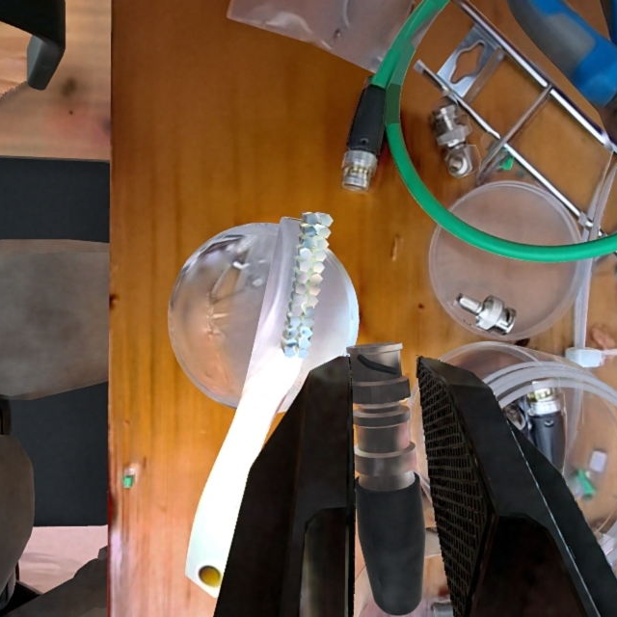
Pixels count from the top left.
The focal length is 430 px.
how far till the fingertips are even with the metal rack seen at (467, 57)
(A) 12.0 centimeters
(B) 5.9 centimeters
Answer: A
Where is the metal rack seen at (467, 57) left-right relative to the gripper fingers, and how far?
(A) left 4.2 centimeters
(B) right 4.2 centimeters
Answer: B
Suppose you drive the end effector forward by 3.6 centimeters. Would you still come up short of the silver bnc plug seen at (503, 314)?
(A) Yes
(B) No
Answer: A
